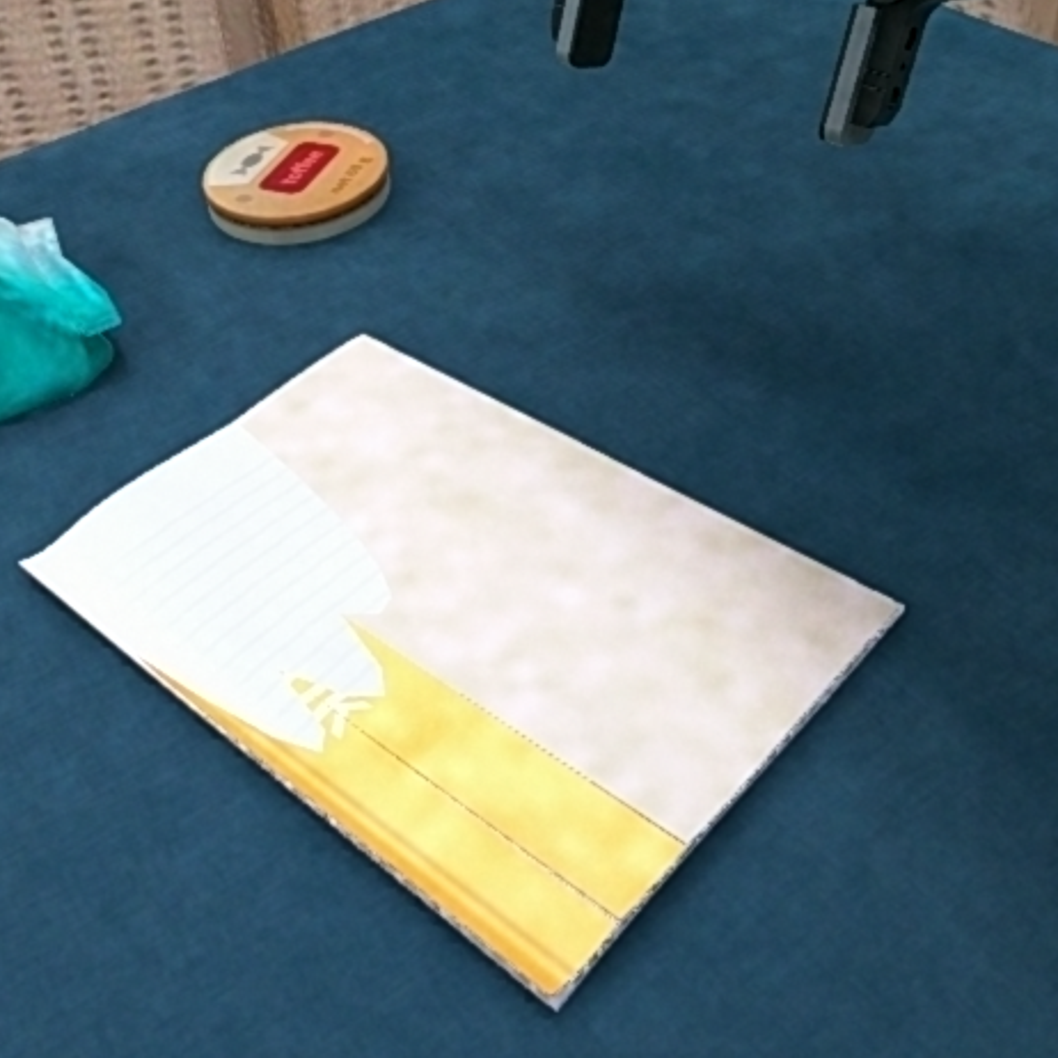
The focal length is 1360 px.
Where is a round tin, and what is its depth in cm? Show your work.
Position in the image: (296, 161)
Opposite edges: (204, 192), (386, 156)
Apparent size = √((386 − 204)² + (192 − 156)²) = 186 px
Actual size ≈ 7.8 cm
Depth = focal length × actual size / apparent size = 1360 × 7.8 / 186 = 57.0 cm
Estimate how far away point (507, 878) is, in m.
0.32
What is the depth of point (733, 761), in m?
0.34
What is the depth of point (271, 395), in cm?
47.2
